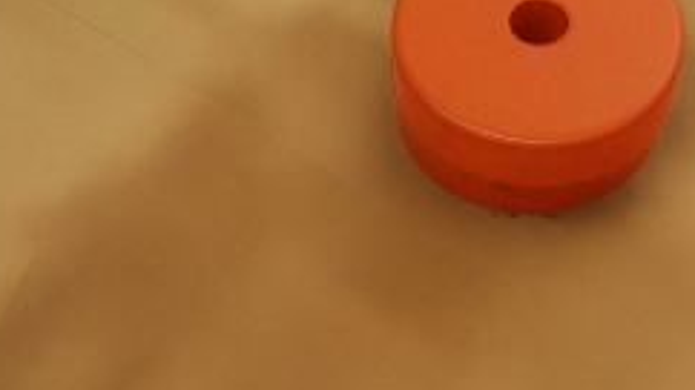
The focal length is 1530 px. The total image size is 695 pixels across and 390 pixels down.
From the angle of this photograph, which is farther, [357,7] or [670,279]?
[357,7]

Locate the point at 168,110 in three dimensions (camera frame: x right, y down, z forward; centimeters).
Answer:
(-2.4, -1.2, 21.0)

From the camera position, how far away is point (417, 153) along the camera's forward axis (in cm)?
19.6

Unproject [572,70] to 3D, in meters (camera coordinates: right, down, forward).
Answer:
(0.027, -0.015, 0.182)

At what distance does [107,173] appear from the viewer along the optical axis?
0.671ft

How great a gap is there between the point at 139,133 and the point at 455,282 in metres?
0.049

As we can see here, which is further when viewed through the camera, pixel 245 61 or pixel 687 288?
pixel 245 61

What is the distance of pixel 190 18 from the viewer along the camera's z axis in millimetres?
218

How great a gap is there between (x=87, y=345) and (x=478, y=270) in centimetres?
4.9

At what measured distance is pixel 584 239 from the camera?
0.193 metres

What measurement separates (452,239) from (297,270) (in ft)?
0.066

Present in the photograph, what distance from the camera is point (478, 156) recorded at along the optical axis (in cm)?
18.1

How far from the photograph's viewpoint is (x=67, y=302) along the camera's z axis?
19.4 centimetres

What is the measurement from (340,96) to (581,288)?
0.044m

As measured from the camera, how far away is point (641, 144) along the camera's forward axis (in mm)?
184

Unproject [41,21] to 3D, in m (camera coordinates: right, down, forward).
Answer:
(-0.043, -0.025, 0.220)

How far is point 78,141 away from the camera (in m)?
0.208

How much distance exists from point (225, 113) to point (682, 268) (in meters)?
0.065

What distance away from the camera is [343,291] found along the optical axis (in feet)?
0.630

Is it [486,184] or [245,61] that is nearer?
[486,184]

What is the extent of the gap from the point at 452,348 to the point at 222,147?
43mm
